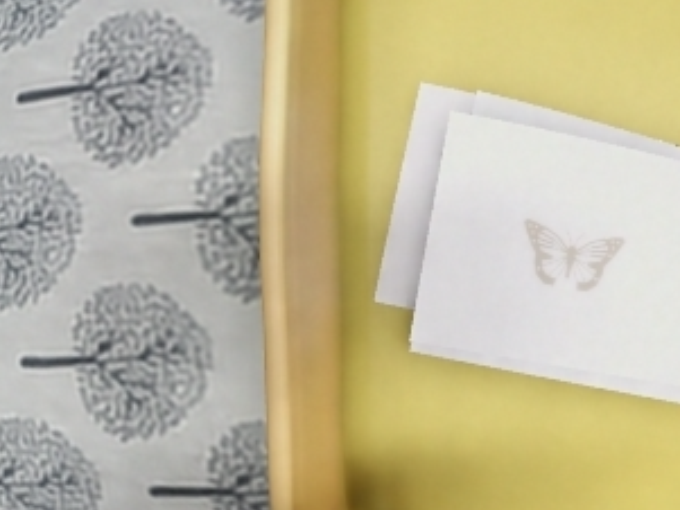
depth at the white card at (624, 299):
20.0 centimetres
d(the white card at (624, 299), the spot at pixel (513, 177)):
4.9 centimetres
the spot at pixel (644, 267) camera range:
19.9 centimetres
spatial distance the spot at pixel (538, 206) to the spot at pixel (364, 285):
5.7 centimetres
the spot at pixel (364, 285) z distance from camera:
21.8 centimetres
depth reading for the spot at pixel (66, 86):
23.1 centimetres
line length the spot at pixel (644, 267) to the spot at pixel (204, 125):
14.3 centimetres
